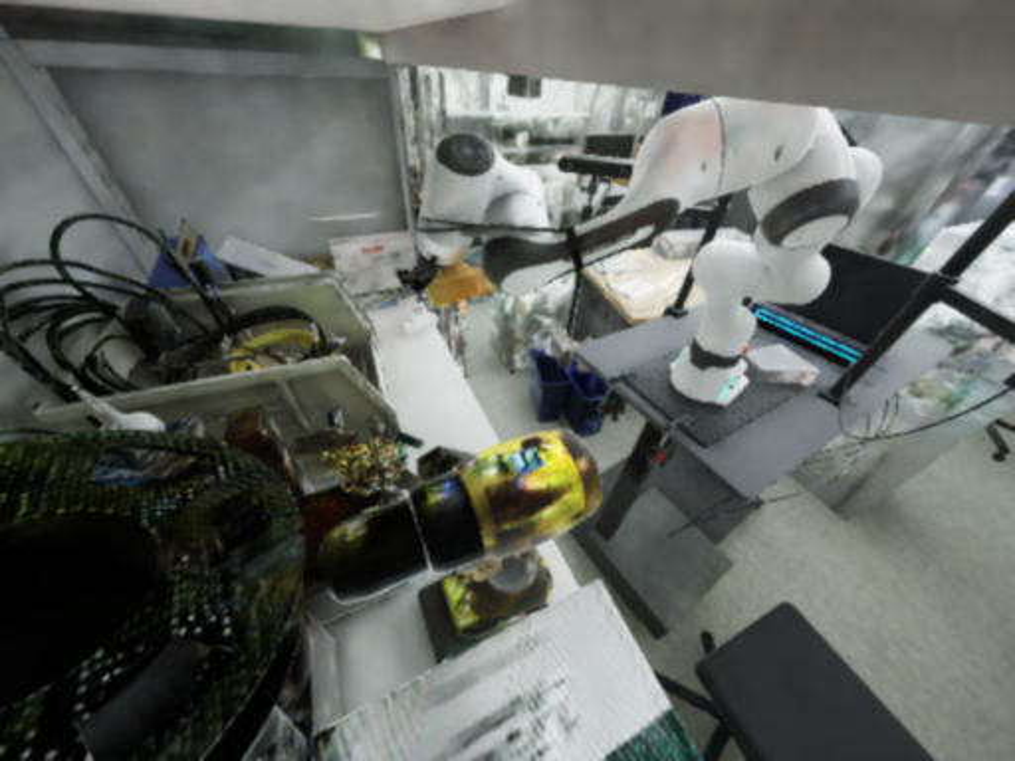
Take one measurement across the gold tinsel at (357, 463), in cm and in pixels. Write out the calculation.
Physical size ≈ 11.6 cm
Edges: (287, 452), (412, 473)
Size in the image = sqrt((412 - 287)^2 + (473 - 452)^2) = 127 px
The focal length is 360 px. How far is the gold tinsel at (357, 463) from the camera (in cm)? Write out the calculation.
Distance from the camera = focal length * physical size / size in the image = 360 * 11.6 / 127 = 32.9 cm
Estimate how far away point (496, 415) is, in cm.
239.7
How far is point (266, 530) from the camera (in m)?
0.188
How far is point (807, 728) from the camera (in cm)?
92.7
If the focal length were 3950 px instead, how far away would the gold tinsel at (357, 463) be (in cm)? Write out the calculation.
Distance from the camera = focal length * physical size / size in the image = 3950 * 11.6 / 127 = 360.8 cm
